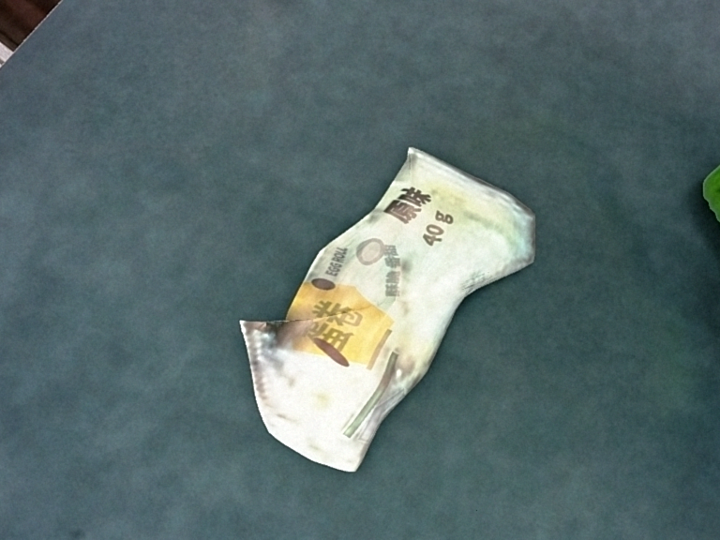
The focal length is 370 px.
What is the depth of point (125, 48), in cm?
27.3
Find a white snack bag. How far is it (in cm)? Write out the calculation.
Pixel: (381, 300)
Opposite edges: (268, 430), (481, 180)
Size in pixels = √((481 - 268)² + (430 - 180)²) = 328 px
Actual size ≈ 20.1 cm
Depth = focal length · actual size / size in pixels = 370 · 20.1 / 328 = 22.7 cm
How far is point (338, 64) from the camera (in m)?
0.271
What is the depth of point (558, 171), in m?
0.254
